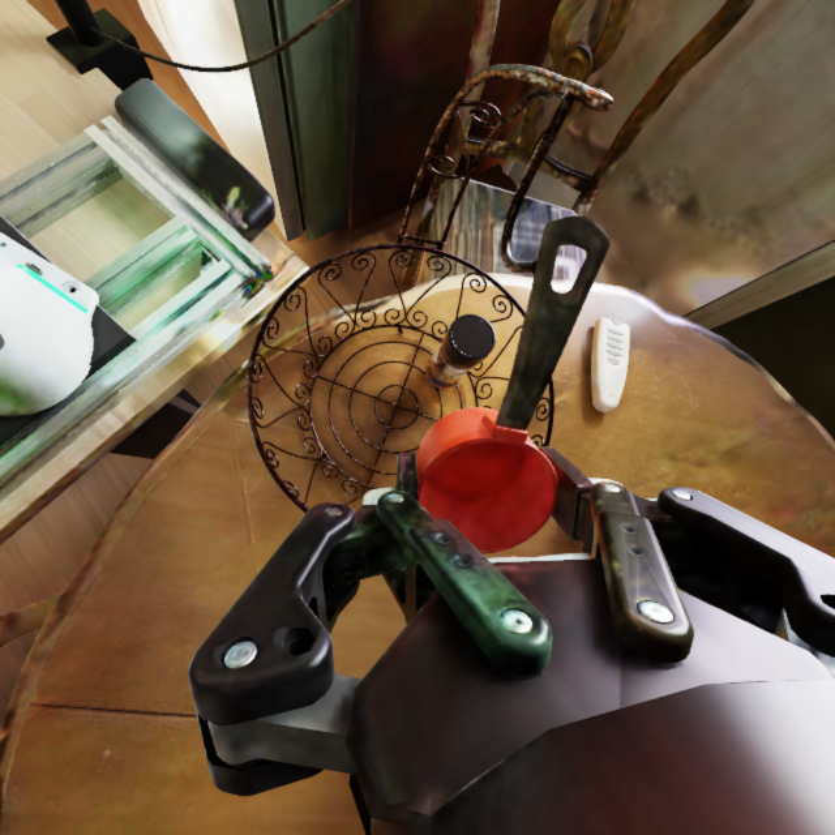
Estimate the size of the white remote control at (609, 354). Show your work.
Real size: about 13.2 cm
Edges: (607, 410), (611, 319)
Size in the image = sqrt((611 - 607)^2 + (410 - 319)^2) = 91 px
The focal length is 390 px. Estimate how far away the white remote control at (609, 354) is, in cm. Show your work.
Distance from the camera = focal length * real size / size in the image = 390 * 13.2 / 91 = 56.6 cm
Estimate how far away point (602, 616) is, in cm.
7.8
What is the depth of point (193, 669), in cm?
6.6
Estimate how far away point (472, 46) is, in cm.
72.3
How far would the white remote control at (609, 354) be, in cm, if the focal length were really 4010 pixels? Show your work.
Distance from the camera = focal length * real size / size in the image = 4010 * 13.2 / 91 = 581.7 cm
